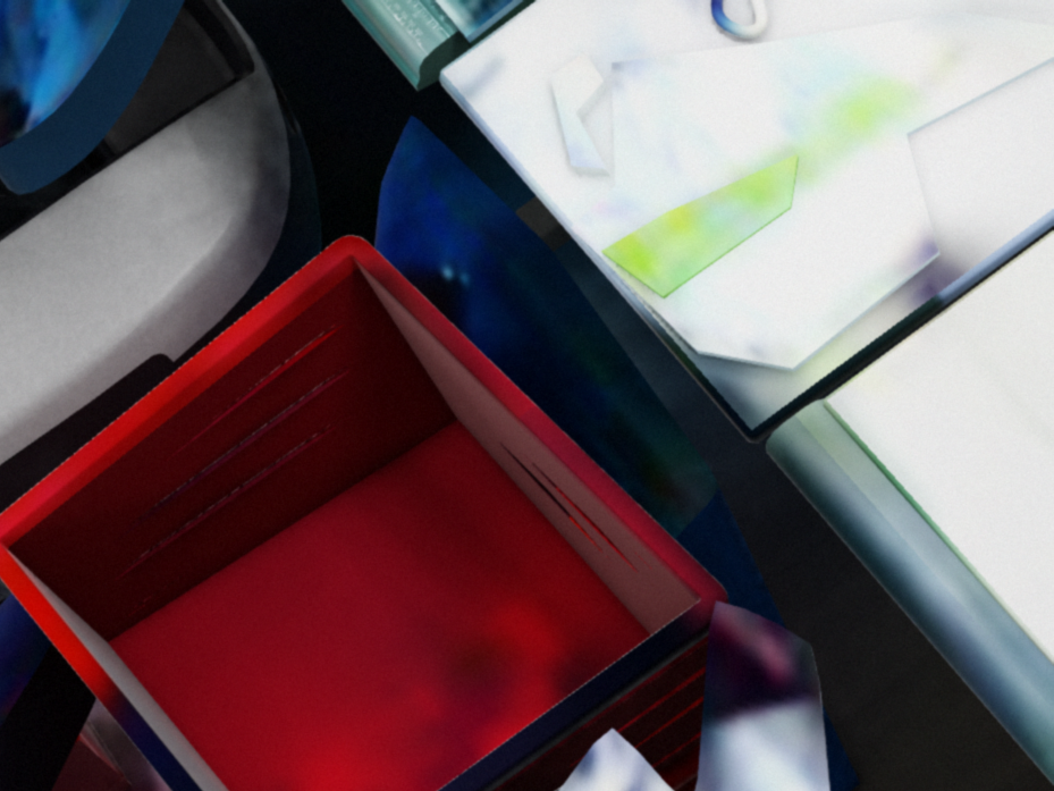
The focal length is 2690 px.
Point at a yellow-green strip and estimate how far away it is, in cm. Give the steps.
Pixel: (710, 215)
Opposite edges: (632, 275), (796, 176)
Apparent span = √((796 - 632)² + (275 - 176)²) = 192 px
Real span ≈ 13.2 cm
Distance from the camera = focal length × real span / apparent span = 2690 × 13.2 / 192 = 184.9 cm
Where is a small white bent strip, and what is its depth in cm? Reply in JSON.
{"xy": [583, 86], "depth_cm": 192.7}
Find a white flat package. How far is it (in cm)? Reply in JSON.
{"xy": [683, 141], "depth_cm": 189.3}
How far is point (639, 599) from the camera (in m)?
2.139
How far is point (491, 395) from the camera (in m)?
2.052
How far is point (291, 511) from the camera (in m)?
2.300
